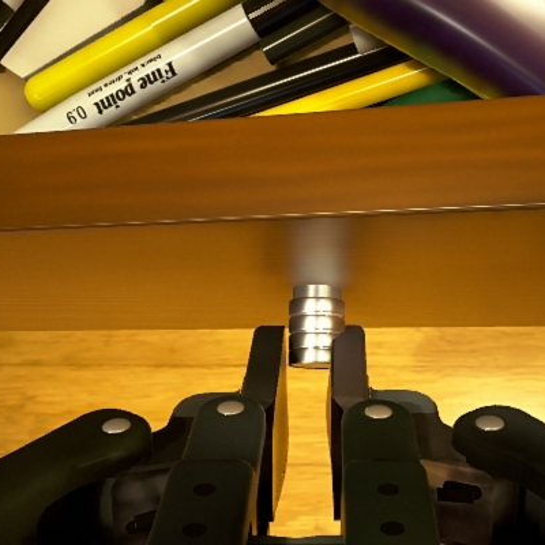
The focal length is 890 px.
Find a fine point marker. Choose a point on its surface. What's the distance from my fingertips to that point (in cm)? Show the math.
Where the fingertips would meet: at (311, 365), depth ≈ 19.7 cm
Fine point marker: at (93, 104), depth ≈ 26.2 cm
Forward = object depth - fingertip depth = 26.2 - 19.7 = 6.5 cm
Right of the fingertips ≈ -6.6 cm
Down from the fingertips ≈ -7.0 cm
Distance = √(forward² + right² + down²) = √(6.5² + (-6.6)² + (-7.0)²) = 11.6 cm
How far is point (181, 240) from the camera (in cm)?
14.8
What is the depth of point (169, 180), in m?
0.138
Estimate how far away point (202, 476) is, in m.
0.124
